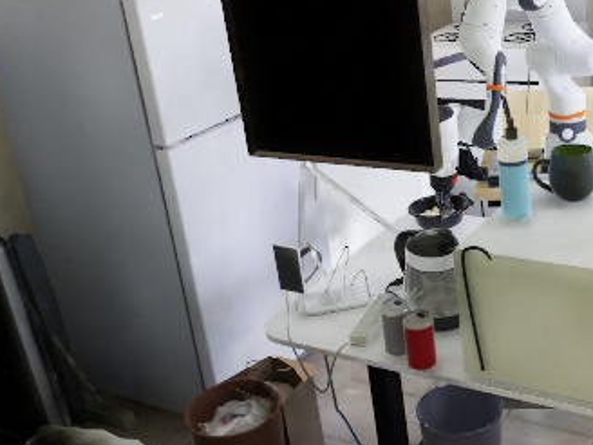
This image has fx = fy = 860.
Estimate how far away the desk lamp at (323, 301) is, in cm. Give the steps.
Actual size ~ 18.0 cm
Opposite edges: (294, 307), (364, 294)
Size in the image = sqrt((364 - 294)**2 + (307 - 294)**2) = 71 px
Distance = focal length * actual size / size in the image = 860 * 18.0 / 71 = 218.0 cm
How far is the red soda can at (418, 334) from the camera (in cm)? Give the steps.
Actual size ~ 13.1 cm
Opposite edges: (416, 309), (423, 370)
Size in the image = sqrt((423 - 416)**2 + (370 - 309)**2) = 61 px
Distance = focal length * actual size / size in the image = 860 * 13.1 / 61 = 184.7 cm
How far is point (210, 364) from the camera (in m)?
2.844
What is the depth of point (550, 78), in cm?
256.0
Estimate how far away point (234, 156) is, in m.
2.837
